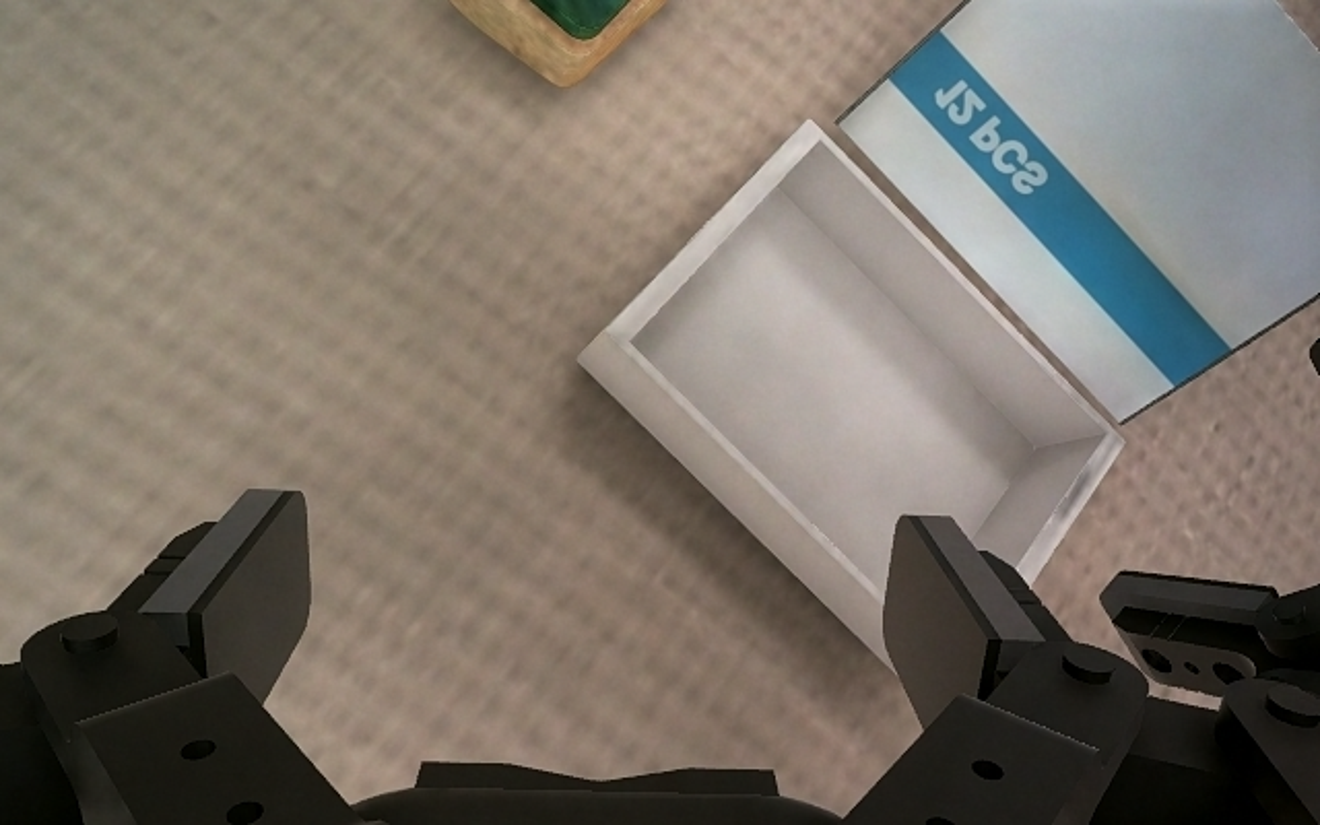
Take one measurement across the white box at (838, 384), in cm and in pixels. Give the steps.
True span ~ 13.6 cm
Endpoints: (691, 237), (1035, 581)
Span in pixels = sqrt((1035 - 691)**2 + (581 - 237)**2) = 486 px
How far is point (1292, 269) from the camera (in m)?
0.270
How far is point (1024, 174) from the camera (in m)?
0.279
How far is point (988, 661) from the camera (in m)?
0.113
